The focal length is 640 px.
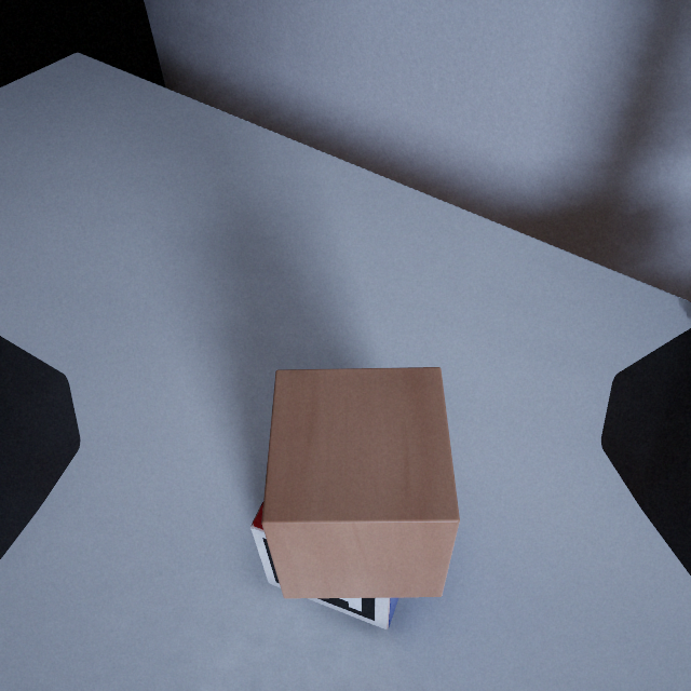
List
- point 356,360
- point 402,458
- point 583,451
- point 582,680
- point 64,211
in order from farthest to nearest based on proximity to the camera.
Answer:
point 64,211 → point 356,360 → point 583,451 → point 582,680 → point 402,458

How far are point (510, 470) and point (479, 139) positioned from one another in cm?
28.3

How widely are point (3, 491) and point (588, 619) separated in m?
0.178

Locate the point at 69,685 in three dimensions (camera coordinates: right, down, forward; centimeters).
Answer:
(-8.0, 9.9, 18.5)

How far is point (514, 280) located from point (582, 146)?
15.7 cm

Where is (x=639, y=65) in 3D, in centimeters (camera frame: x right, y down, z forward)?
(15.9, -15.2, 34.4)

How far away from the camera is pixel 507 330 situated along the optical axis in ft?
0.884

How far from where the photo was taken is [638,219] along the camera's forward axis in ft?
1.317

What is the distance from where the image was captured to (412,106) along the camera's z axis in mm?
454

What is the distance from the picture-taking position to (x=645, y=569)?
20.2 centimetres

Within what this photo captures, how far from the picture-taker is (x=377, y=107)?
47.5 centimetres

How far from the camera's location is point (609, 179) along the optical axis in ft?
1.301

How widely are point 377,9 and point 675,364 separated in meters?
0.418

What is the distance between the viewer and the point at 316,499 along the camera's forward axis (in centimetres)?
12.7

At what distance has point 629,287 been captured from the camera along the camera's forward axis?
28.4cm

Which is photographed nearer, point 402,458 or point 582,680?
point 402,458

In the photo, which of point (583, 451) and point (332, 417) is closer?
point (332, 417)
